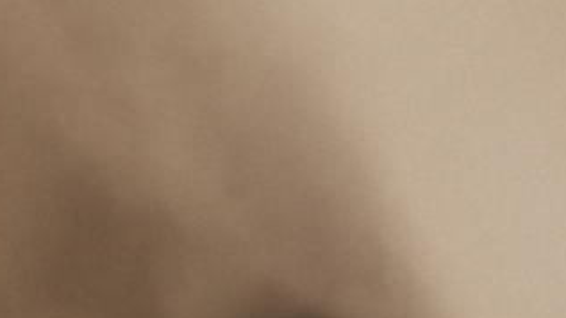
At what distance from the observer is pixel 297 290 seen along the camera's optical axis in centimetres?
21.3

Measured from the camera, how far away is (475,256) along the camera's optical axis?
0.21 m

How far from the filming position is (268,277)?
21.2 cm

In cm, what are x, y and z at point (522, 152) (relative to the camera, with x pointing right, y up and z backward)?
(4.1, 0.1, -21.2)

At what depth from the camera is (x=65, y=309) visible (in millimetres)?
211

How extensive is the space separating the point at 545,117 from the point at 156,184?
0.221ft

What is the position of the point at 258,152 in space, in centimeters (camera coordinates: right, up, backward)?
(-0.4, 0.1, -20.8)

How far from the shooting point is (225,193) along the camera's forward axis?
0.21 meters

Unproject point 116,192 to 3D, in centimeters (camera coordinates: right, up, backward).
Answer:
(-2.8, -0.6, -20.7)

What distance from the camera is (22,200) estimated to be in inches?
8.13

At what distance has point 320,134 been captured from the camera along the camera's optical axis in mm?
208

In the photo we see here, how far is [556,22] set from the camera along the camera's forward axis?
0.21 metres

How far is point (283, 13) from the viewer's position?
20.4cm
